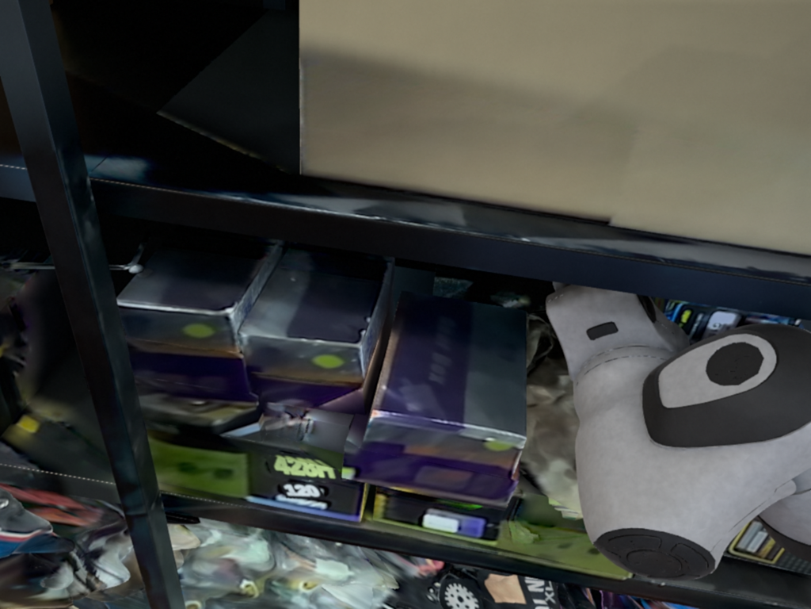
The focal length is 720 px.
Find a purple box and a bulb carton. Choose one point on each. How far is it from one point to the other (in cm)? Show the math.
Purple box: pixel (355, 460), depth ≈ 55.4 cm
Bulb carton: pixel (307, 336), depth ≈ 53.4 cm
Gap across the image ≈ 10.2 cm
Depth gap = 55.4 - 53.4 = 2.0 cm
Straight-line distance = √(gap across the image² + depth gap²) = √(10.2² + 2.0²) = 10.4 cm
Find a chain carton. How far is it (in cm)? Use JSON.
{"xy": [297, 477], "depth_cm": 59.4}
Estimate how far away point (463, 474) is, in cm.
54.2
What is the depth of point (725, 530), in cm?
41.4
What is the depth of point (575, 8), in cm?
37.4
